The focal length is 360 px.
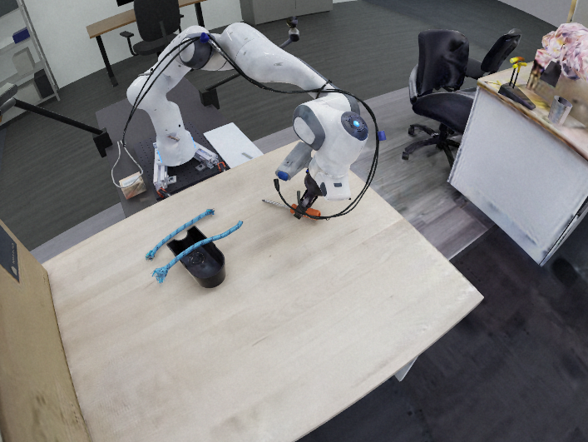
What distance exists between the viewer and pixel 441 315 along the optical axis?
812mm

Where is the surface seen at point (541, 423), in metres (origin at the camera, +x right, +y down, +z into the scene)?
(1.252, 0.949, 1.280)

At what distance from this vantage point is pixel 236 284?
0.89m

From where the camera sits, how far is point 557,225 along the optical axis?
1609 mm

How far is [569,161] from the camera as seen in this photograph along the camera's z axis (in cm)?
141.5

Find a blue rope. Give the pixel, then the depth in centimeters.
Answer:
[162, 273], 84.4 centimeters

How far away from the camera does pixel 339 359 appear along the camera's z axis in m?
0.75

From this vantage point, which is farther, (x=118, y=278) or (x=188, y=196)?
(x=188, y=196)

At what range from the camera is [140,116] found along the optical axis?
5.777 feet

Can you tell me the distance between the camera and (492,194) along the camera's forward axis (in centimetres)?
196.9

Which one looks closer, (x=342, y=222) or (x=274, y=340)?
(x=274, y=340)

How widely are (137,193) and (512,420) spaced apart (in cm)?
198.6

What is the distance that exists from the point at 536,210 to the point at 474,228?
0.47 meters

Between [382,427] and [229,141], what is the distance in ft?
4.65

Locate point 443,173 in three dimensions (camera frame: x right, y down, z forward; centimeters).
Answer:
(108.9, -35.8, 245.3)

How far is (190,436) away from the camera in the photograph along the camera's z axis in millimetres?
633

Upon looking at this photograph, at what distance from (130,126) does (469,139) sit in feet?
6.30

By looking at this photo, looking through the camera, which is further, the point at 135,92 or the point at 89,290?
the point at 135,92
